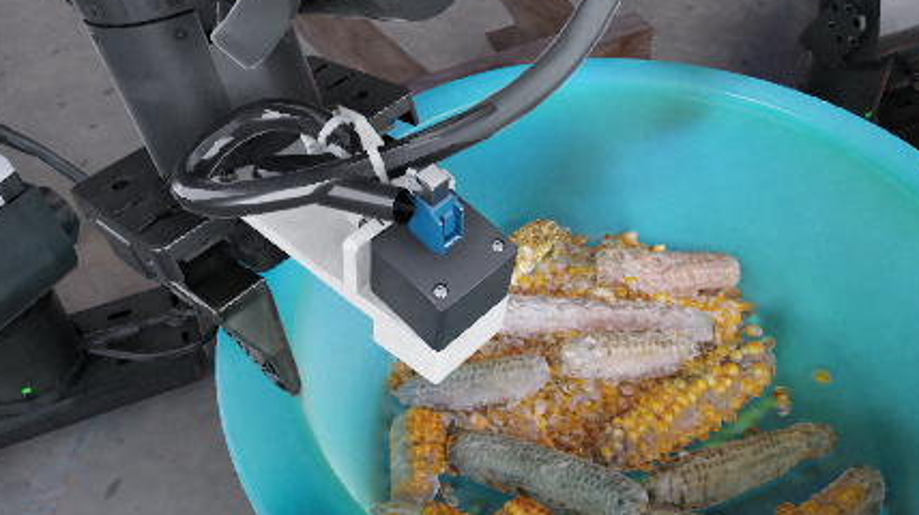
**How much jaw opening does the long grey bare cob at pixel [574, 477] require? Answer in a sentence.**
I'd estimate 29 millimetres.

